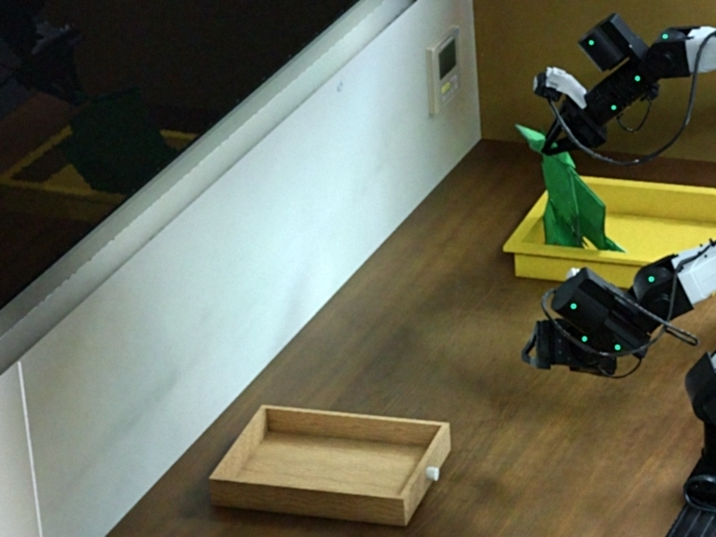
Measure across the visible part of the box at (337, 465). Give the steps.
True span ~ 30.4 cm
Edge pixels: (225, 455), (438, 475)
Apparent span = sqrt((438 - 225)**2 + (475 - 455)**2) = 214 px
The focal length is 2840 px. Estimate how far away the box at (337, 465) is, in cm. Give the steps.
Depth = focal length * true span / apparent span = 2840 * 30.4 / 214 = 403.4 cm
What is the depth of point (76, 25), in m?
3.77
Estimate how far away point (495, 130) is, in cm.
506.9
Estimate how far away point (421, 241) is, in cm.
470.5
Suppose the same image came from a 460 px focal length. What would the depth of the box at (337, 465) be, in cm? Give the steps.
Depth = focal length * true span / apparent span = 460 * 30.4 / 214 = 65.3 cm
